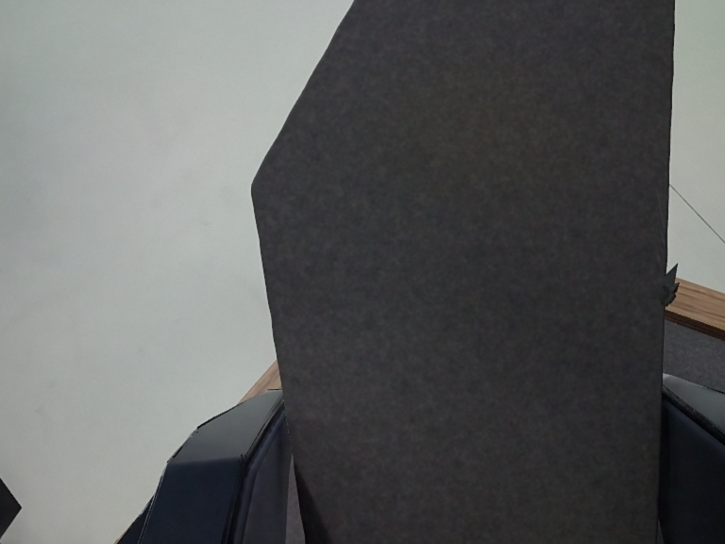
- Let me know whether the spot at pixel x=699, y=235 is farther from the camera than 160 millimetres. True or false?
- true
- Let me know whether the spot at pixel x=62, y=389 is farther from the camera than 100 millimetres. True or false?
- true
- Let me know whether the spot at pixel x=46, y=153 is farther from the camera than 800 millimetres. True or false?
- false
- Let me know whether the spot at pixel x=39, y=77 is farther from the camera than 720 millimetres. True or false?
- false
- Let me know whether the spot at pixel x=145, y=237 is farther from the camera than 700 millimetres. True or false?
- false
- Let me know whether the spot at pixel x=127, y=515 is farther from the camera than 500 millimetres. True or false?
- false
